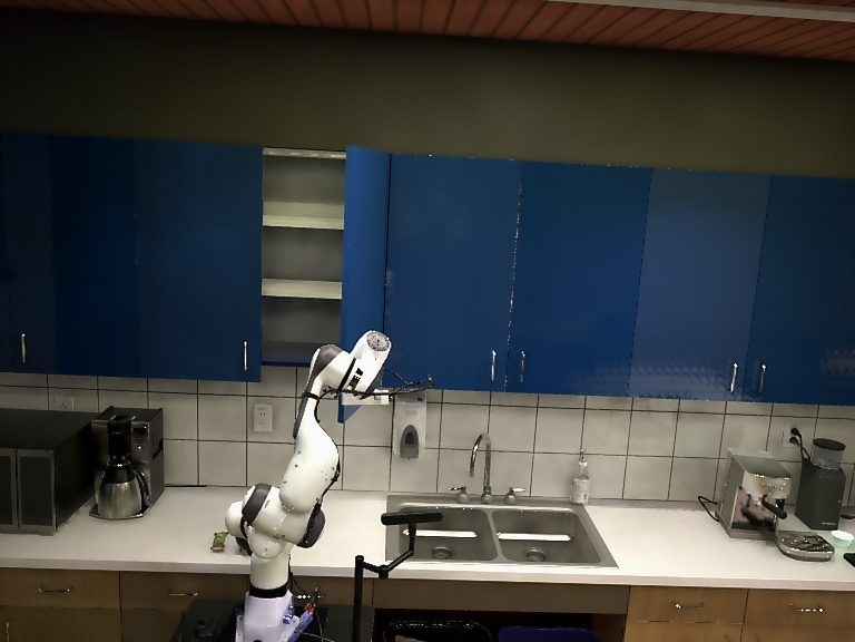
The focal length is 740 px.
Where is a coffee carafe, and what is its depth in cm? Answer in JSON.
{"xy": [120, 497], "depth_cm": 275.7}
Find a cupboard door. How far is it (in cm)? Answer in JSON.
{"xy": [47, 243], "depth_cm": 254.2}
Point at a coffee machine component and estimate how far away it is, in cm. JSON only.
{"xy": [816, 551], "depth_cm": 273.6}
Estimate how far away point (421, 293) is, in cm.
262.4
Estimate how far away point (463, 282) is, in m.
2.62
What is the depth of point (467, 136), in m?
2.55
